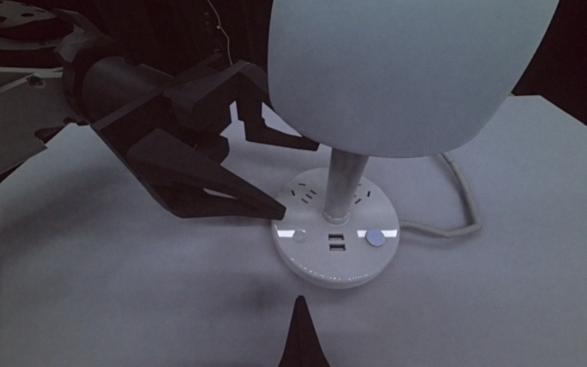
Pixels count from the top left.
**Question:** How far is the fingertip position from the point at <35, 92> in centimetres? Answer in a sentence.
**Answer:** Right now, the point at <35, 92> is 21.7 centimetres from the gripper tips.

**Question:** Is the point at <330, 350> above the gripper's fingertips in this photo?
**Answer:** No.

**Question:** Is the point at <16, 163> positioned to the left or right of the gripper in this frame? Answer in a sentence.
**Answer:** To line up with the point at <16, 163>, the gripper must shift left.

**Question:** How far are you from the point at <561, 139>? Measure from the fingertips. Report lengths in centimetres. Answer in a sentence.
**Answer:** Right now, the point at <561, 139> is 43.0 centimetres from the gripper tips.

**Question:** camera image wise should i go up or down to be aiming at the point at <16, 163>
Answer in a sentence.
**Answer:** In the camera picture, the vertical way to aim at the point at <16, 163> is up.

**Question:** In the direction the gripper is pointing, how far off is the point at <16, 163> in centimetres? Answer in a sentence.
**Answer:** Depth-wise, along the approach, the point at <16, 163> lies in front of the fingers by 6.4 centimetres.

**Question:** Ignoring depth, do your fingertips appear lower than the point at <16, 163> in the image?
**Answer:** Yes.

